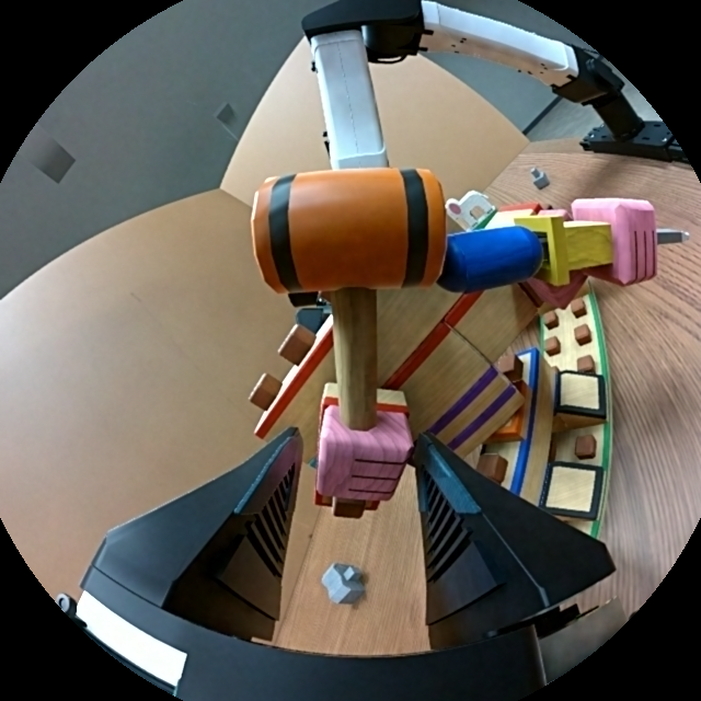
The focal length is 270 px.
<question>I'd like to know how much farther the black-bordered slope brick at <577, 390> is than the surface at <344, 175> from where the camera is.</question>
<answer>Approximately 3.2 inches.</answer>
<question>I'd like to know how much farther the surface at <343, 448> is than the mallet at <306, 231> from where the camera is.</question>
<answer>Approximately 1.1 inches.</answer>
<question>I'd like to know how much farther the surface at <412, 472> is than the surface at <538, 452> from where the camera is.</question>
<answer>Approximately 7.0 inches.</answer>
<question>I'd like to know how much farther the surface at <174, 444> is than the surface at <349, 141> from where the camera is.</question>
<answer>Approximately 5.7 inches.</answer>
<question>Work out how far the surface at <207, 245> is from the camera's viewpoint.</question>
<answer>Approximately 24.8 inches.</answer>
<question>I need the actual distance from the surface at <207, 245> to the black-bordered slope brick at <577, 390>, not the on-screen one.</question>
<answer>Approximately 31.6 inches.</answer>
